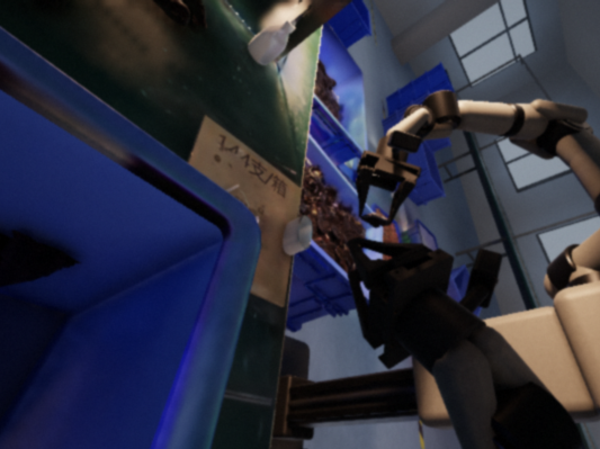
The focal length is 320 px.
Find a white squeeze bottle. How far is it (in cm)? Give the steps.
Position in the image: (270, 37)
Opposite edges: (253, 59), (284, 28)
Apparent size = √((284 − 253)² + (59 − 28)²) = 44 px
Real size ≈ 6.6 cm
Depth = focal length × real size / apparent size = 320 × 6.6 / 44 = 48.0 cm
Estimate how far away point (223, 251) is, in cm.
13.2
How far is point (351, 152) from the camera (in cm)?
117.4
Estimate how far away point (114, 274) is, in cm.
16.6
